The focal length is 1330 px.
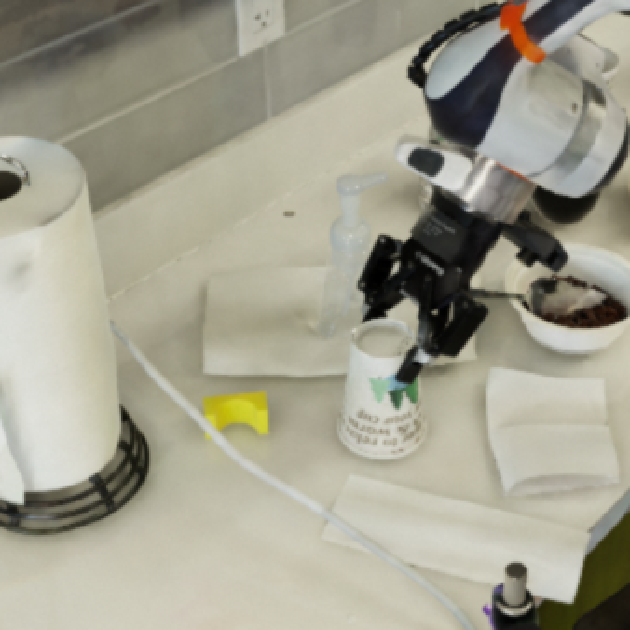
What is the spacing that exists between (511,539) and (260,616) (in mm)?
236

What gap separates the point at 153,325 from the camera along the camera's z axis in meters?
1.469

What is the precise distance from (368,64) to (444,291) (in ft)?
1.842

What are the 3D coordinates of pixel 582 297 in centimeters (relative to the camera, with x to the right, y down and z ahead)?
(29.3, -1.9, 144.3)

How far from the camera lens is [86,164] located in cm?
141.3

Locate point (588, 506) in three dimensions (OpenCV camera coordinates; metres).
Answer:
(0.258, 0.180, 1.246)

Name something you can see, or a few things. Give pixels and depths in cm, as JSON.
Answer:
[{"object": "paper towel roll", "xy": [21, 278], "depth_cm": 106.6}]

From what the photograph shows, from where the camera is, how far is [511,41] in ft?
3.357

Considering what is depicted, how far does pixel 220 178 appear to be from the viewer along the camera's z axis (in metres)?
1.563

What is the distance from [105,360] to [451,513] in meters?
0.346

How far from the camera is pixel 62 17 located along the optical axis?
130.4 centimetres

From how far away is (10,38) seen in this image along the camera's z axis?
1.270 metres

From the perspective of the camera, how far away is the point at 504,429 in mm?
1308

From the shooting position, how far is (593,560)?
1.306 m
